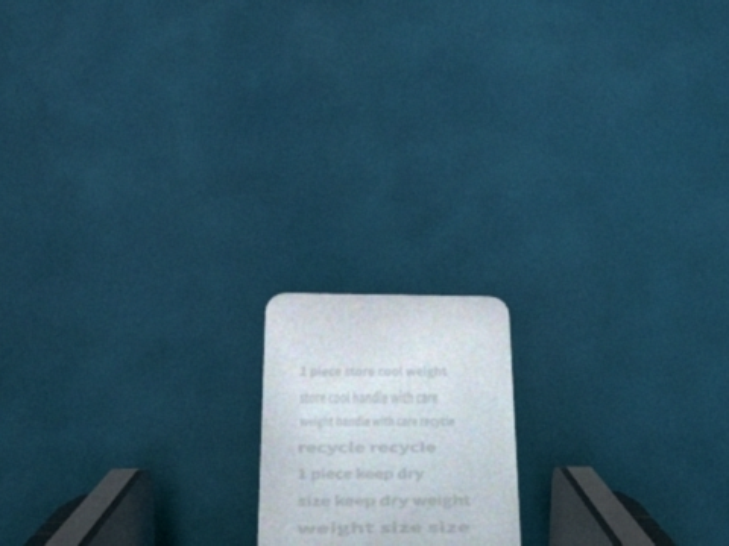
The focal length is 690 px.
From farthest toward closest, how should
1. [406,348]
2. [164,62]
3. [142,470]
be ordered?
[164,62]
[406,348]
[142,470]

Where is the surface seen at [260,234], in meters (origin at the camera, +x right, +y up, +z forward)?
(-0.025, 0.009, 0.169)

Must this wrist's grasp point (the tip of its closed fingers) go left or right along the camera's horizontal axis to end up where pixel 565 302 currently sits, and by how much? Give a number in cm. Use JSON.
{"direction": "right", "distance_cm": 5.0}

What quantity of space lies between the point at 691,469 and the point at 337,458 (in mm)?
80

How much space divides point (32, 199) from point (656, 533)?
155 millimetres

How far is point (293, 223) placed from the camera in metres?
0.170

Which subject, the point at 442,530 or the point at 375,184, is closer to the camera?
the point at 442,530

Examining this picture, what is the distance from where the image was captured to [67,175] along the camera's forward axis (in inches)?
6.83

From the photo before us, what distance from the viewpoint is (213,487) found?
0.154 meters

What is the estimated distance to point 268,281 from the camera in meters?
0.166

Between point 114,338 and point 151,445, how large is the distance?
0.026 m

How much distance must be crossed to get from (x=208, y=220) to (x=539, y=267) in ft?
0.266

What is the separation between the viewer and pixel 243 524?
0.499 ft

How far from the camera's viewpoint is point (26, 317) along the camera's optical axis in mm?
165

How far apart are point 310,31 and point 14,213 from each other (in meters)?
0.087

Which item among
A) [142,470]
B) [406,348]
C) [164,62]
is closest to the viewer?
[142,470]

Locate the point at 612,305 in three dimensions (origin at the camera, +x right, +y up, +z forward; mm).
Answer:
(59, -8, 163)

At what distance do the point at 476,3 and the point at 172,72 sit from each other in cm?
8.2

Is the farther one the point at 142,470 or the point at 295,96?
the point at 295,96

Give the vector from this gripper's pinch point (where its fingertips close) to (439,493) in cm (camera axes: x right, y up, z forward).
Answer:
(1.8, 0.0, 0.6)

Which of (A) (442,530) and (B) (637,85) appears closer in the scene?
(A) (442,530)

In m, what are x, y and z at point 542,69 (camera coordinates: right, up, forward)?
(0.047, 0.053, 0.180)

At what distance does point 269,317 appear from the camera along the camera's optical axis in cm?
16.2

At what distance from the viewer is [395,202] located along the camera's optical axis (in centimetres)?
17.1

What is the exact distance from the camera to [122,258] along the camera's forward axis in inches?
6.61

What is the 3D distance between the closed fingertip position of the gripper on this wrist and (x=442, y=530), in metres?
0.021
